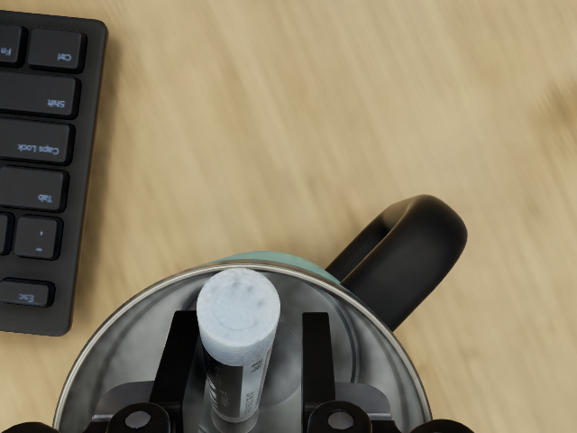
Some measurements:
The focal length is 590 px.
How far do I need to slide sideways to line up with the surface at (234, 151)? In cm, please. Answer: Left: 1.3 cm.
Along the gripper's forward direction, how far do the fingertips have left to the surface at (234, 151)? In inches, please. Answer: About 4.2 in.
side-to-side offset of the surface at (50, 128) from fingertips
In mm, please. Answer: Left: 83 mm.
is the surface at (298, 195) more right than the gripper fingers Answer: Yes.
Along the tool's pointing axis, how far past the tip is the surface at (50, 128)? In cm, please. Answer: About 8.8 cm.
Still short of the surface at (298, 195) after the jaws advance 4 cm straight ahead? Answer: Yes.
